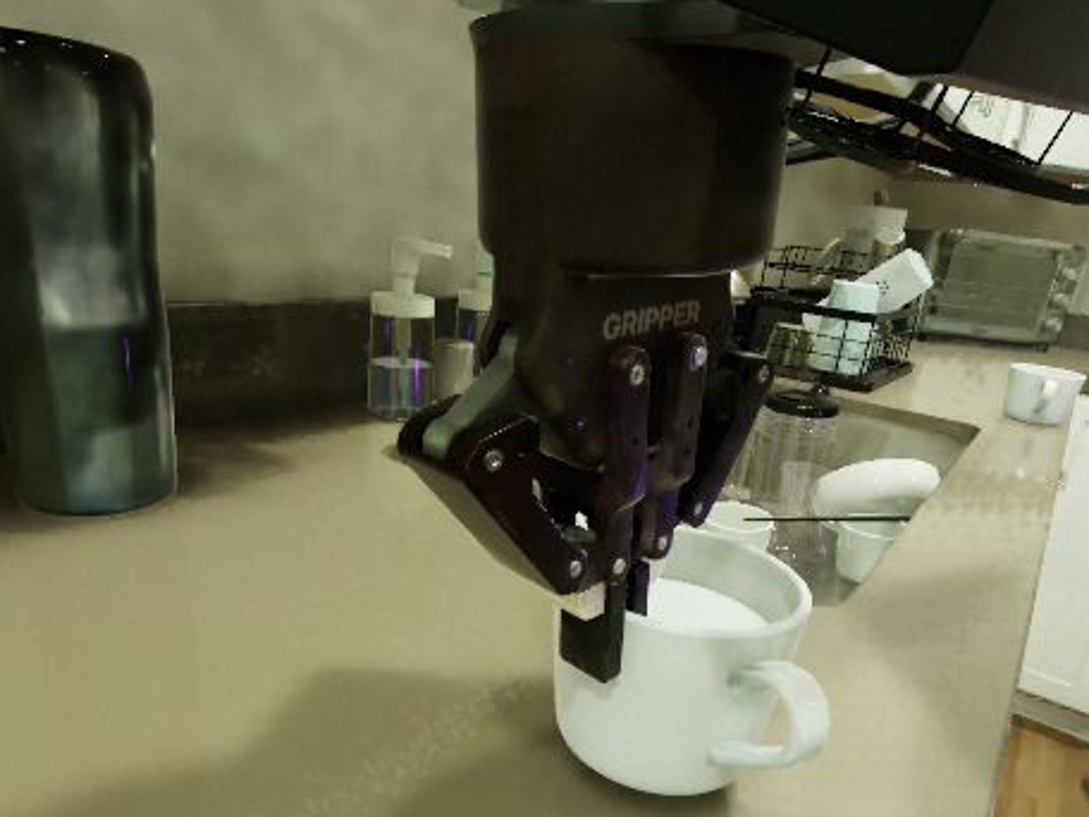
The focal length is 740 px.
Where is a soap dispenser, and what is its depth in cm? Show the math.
Position in the image: (402, 361)
Edge pixels: (398, 420), (402, 318)
Size in the image = sqrt((402 - 398)^2 + (420 - 318)^2) = 102 px
Actual size ≈ 9.6 cm
Depth = focal length * actual size / size in the image = 740 * 9.6 / 102 = 69.6 cm
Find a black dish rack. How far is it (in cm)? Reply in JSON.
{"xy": [774, 302], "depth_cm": 116.5}
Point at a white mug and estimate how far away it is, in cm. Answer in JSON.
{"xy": [677, 660], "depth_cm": 22.8}
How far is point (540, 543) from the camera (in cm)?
18.4
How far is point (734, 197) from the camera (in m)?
0.157
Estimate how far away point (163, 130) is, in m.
0.587
